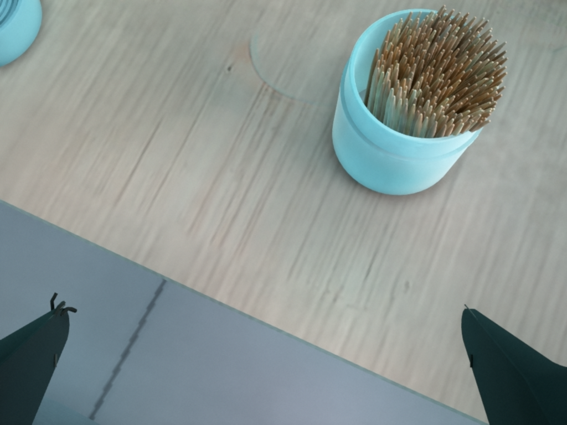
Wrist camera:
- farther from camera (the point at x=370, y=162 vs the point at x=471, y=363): The point at x=370, y=162.
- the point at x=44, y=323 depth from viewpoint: 0.116 m.
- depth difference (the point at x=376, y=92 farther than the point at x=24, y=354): 0.084 m.
